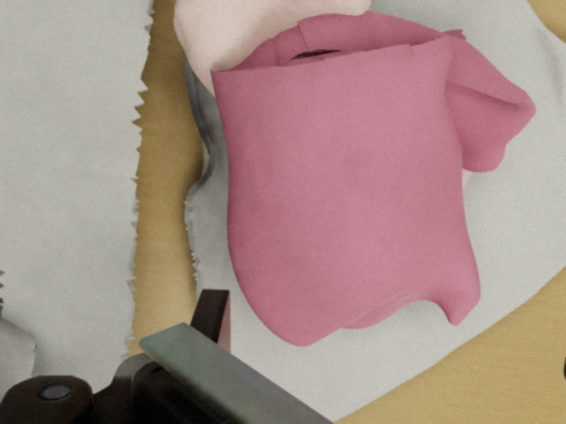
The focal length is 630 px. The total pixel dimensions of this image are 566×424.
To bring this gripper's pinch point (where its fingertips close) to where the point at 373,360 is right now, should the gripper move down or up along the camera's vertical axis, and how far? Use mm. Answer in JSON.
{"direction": "down", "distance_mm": 59}

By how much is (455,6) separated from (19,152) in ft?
0.705

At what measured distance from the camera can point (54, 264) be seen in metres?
0.285

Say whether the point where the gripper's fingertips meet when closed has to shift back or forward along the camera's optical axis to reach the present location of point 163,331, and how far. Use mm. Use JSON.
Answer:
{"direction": "back", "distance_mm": 60}

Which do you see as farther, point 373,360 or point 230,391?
point 373,360

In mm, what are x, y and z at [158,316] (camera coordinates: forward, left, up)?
(333, 65, -55)

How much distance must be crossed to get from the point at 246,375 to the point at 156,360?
0.016 m

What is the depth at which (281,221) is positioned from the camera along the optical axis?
23.7 cm

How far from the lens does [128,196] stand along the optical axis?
0.277m

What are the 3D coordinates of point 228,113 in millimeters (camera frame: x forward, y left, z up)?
(239, 21, 37)

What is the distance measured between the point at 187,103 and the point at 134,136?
45mm

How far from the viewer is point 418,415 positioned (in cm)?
38.4

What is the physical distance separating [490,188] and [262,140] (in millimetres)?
167

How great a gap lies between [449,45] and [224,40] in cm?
9.4

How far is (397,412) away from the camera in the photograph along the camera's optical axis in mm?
380

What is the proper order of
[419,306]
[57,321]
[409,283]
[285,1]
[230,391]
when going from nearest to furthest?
[230,391] < [285,1] < [409,283] < [57,321] < [419,306]

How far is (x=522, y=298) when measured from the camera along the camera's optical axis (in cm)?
36.9

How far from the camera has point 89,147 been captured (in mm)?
260

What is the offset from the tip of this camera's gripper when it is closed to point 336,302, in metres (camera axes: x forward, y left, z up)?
(0.085, 0.008, -0.010)

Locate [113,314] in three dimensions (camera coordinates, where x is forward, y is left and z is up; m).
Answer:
(0.286, 0.077, -0.046)

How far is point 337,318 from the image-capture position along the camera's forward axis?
0.266 metres

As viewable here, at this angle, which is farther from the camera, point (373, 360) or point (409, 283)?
point (373, 360)

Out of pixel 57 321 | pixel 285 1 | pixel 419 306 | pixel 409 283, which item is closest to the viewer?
pixel 285 1

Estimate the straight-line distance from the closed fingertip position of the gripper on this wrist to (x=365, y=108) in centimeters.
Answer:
9.0

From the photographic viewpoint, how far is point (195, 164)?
0.314 metres

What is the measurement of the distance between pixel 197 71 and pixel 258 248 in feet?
0.251

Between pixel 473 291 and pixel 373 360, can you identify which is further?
pixel 373 360
